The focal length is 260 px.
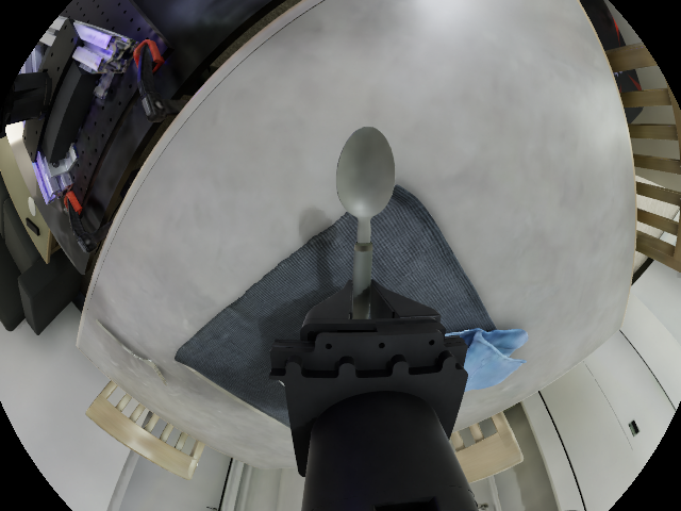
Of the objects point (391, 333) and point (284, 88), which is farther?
point (284, 88)

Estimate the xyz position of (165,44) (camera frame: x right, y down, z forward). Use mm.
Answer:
(-180, -217, 152)

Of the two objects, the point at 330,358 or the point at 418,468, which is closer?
the point at 418,468

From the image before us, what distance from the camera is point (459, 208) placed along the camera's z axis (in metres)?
0.22

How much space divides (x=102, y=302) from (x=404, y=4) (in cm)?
58.3

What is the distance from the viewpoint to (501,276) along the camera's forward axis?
254 mm

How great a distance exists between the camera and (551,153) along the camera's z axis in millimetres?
184

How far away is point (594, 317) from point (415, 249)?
1.370 feet

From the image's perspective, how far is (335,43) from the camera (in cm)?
15.6

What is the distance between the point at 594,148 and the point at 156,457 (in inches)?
49.71

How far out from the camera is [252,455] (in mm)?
586

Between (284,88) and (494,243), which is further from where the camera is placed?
(494,243)

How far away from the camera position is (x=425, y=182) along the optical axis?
0.21m

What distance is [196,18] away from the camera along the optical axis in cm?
15.1

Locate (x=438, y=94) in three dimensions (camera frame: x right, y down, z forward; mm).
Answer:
(82, -135, 173)

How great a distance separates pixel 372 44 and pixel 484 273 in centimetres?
25.2

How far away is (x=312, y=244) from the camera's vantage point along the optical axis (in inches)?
9.43
